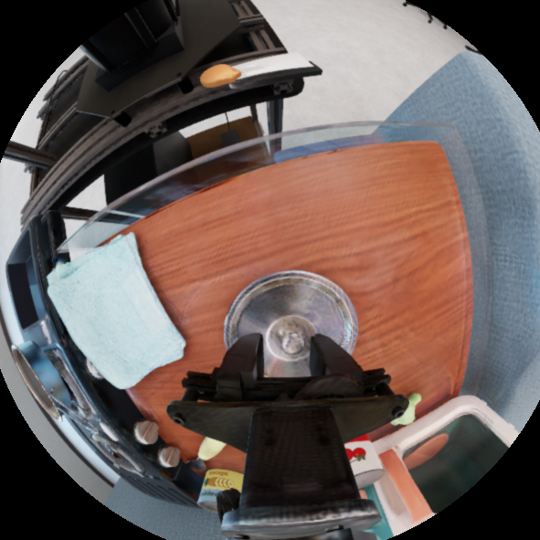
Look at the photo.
Now find how far the light blue folded towel located at (x=115, y=305) is from the stove knob located at (x=151, y=429). Use centimetres.
Roughly 14.6 cm in a straight line.

What's the camera's distance to the stove knob located at (x=151, y=429)? Use centimetres.
Looks like 14.8 cm.

What is the depth value of the light blue folded towel located at (x=115, y=305)? Use centimetres.
Around 13.4 cm.

Depth to the point at (x=494, y=210), please. Use centimetres.
Roughly 12.2 cm from the viewpoint.

From the point at (x=494, y=210), how far is the point at (x=336, y=260)? Use centimetres.
Just about 22.1 cm.

Is the point at (x=135, y=166) at a shallower depth than the point at (x=336, y=260)?
No

Say how far the point at (x=458, y=333) is from the point at (x=135, y=166). Use centimetres.
That's roughly 60.6 cm.

